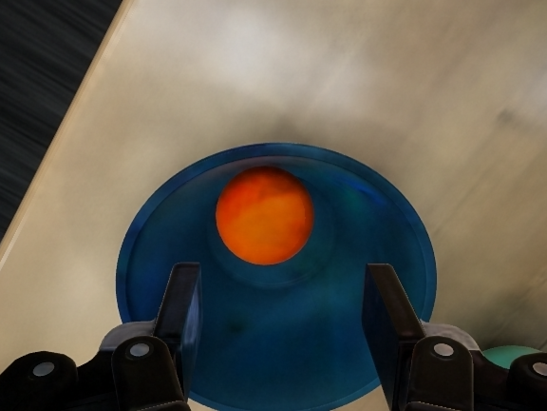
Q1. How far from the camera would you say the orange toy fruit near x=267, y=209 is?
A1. approx. 19.1 cm

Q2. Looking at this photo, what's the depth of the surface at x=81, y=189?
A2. approx. 24.1 cm

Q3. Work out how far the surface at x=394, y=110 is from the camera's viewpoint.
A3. approx. 23.0 cm

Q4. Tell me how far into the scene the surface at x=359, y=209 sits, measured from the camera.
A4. approx. 21.9 cm

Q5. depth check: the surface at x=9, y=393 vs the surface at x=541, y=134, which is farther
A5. the surface at x=541, y=134

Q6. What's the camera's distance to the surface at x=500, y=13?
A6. approx. 21.5 cm

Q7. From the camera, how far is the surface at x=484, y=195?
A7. approx. 24.7 cm

